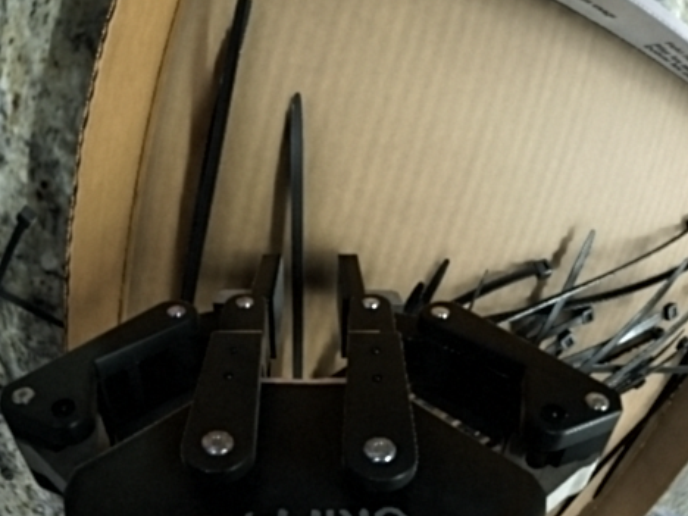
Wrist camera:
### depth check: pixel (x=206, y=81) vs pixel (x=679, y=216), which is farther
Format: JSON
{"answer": "pixel (x=679, y=216)"}

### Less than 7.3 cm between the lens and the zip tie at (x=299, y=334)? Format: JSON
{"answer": false}

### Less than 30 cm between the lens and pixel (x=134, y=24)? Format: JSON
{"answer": true}

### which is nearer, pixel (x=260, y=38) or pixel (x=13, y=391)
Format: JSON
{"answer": "pixel (x=13, y=391)"}

